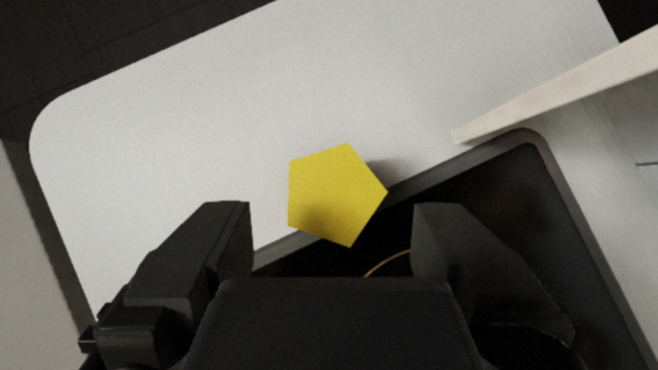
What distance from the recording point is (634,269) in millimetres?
176

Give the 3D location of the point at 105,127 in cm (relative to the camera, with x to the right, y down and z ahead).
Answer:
(-11.2, -3.0, 18.0)

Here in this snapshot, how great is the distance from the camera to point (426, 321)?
37 mm

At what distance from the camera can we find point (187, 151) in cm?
17.9

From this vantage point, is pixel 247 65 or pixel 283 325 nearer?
pixel 283 325

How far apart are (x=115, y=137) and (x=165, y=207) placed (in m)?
0.043

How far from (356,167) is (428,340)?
0.343 ft

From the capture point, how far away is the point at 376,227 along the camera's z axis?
17.4 cm

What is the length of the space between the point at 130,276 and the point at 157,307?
0.427 ft

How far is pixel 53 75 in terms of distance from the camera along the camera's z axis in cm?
74.5

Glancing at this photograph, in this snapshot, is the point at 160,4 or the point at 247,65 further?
the point at 160,4

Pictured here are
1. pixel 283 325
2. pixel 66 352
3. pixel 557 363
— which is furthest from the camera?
pixel 66 352

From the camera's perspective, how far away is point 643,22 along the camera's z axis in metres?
0.725

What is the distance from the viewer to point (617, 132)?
177 mm

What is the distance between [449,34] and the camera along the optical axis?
17.9 cm

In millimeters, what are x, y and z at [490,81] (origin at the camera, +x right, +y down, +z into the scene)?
(82, -53, 178)

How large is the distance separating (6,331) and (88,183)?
226mm
